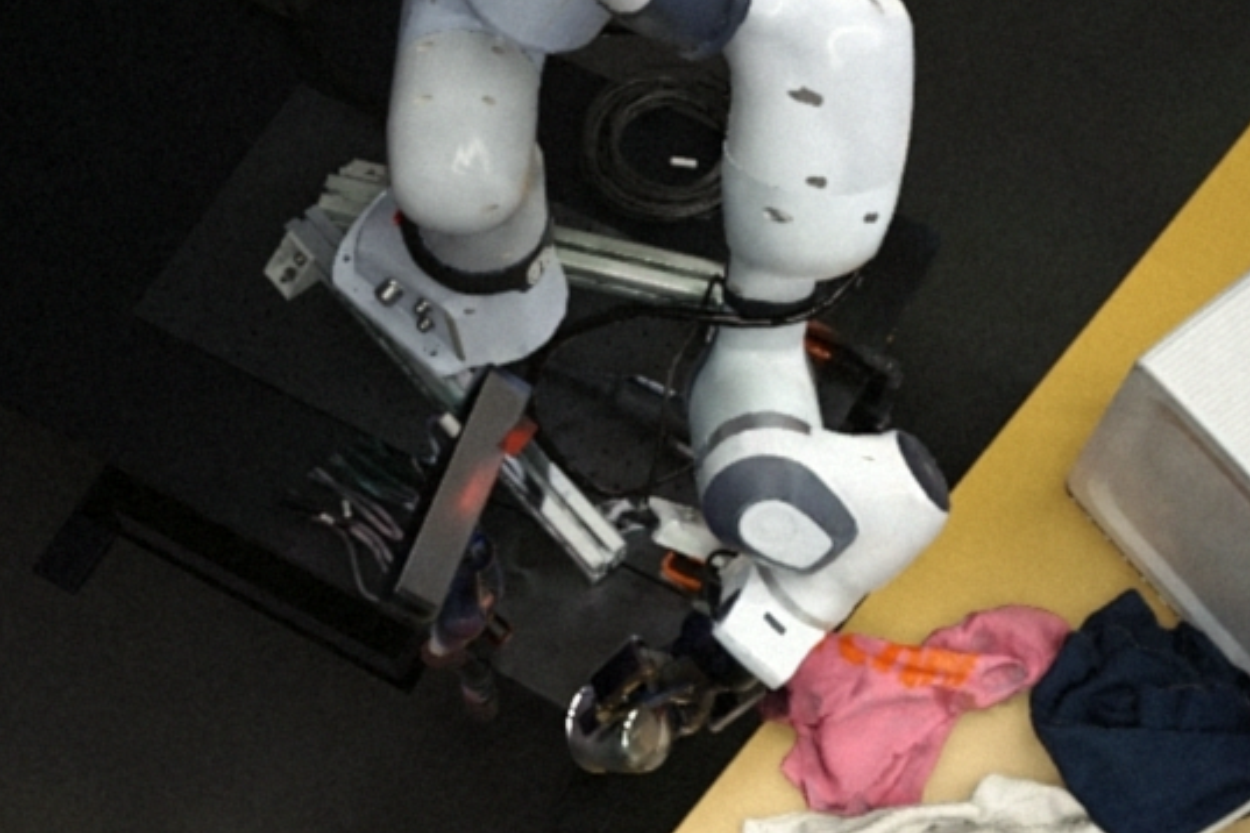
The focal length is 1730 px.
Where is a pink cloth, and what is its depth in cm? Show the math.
Position in the image: (878, 743)
Edge pixels: (798, 788), (987, 609)
Size in pixels = sqrt((987 - 798)^2 + (788 - 609)^2) = 260 px
Real size: about 23.7 cm
Distance = focal length * real size / size in pixels = 1730 * 23.7 / 260 = 157.7 cm
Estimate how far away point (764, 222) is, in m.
1.046
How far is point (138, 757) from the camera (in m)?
2.305
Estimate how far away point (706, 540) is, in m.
1.324
